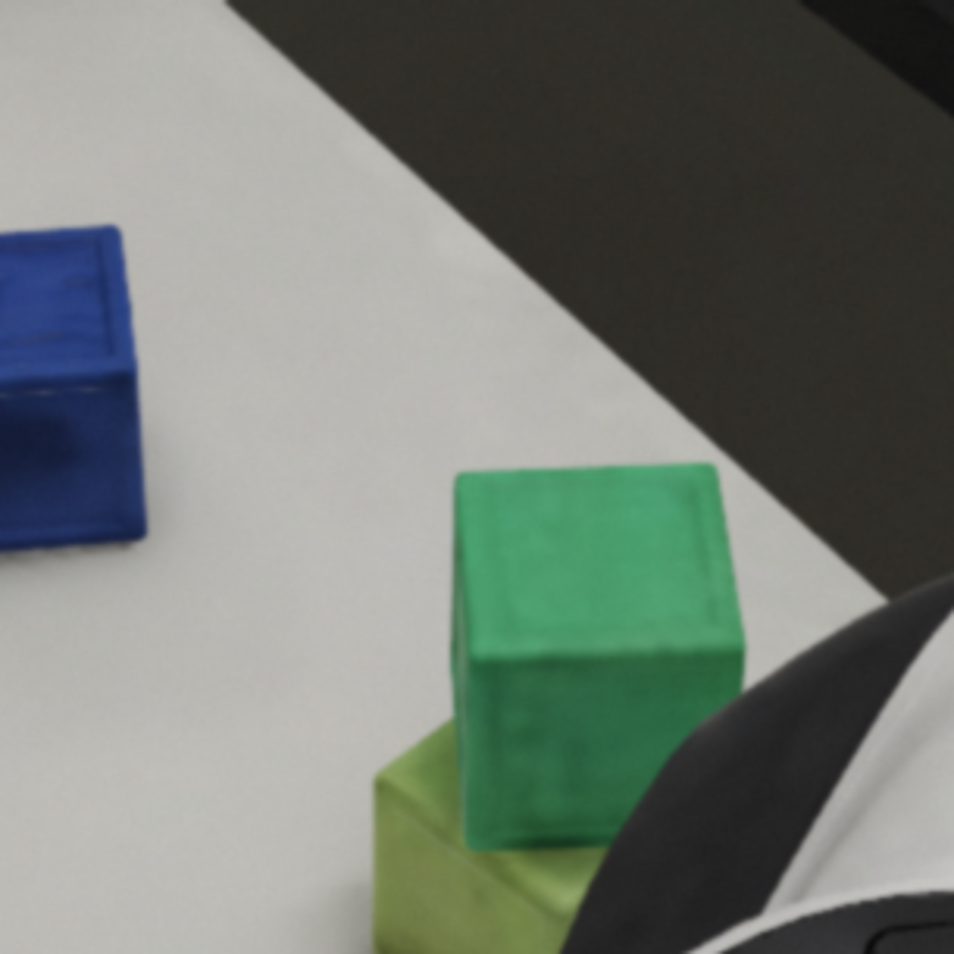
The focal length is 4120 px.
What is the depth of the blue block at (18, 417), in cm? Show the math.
Real size ≈ 7.4 cm
Edges: (3, 232), (30, 550)
Apparent size = √((30 - 3)² + (550 - 232)²) = 319 px
Depth = focal length · real size / apparent size = 4120 · 7.4 / 319 = 95.6 cm
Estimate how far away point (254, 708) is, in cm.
92.7
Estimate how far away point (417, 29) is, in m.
2.156
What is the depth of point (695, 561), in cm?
81.0
